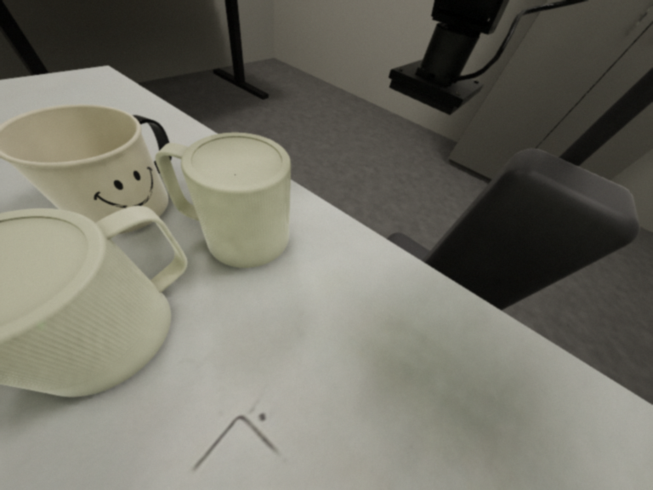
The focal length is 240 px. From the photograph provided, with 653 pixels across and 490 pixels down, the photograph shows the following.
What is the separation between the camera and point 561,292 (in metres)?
1.29

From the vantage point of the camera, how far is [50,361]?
11.5 cm

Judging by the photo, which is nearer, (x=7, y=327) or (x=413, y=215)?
(x=7, y=327)

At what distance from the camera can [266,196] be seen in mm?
177

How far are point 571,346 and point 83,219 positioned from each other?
1.67 m

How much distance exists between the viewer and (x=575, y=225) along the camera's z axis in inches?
12.82

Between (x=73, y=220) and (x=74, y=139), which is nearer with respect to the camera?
(x=73, y=220)

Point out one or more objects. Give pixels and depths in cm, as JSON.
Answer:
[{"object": "cream mug", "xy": [99, 315], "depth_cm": 12.4}]

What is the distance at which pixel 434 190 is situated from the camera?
1.68 m

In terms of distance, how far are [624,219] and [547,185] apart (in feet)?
0.31

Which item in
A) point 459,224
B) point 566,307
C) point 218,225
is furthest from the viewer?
point 566,307

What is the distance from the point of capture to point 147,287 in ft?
0.55

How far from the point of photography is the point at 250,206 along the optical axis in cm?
17.6

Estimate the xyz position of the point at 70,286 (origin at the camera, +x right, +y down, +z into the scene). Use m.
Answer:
(-0.120, 0.019, 0.110)

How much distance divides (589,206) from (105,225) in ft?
1.69

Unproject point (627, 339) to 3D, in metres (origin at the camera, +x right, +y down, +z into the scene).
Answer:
(1.494, 0.470, 1.168)

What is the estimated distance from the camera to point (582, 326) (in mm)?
1172

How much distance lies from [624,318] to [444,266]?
1560 mm
